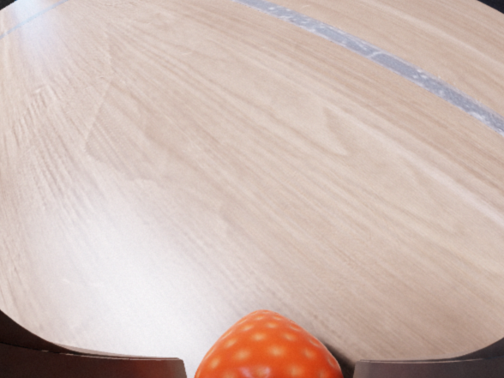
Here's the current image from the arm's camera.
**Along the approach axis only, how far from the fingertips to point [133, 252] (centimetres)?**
Point [133, 252]: 4.5 cm.

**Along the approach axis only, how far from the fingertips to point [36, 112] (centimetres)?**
Point [36, 112]: 11.9 cm.

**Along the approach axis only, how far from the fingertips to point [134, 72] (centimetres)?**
Point [134, 72]: 14.6 cm.

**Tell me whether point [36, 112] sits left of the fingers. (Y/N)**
Y.

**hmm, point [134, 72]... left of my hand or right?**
The answer is left.

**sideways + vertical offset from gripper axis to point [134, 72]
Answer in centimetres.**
The gripper should go 10.8 cm left and 12.4 cm up.

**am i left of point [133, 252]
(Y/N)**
N.

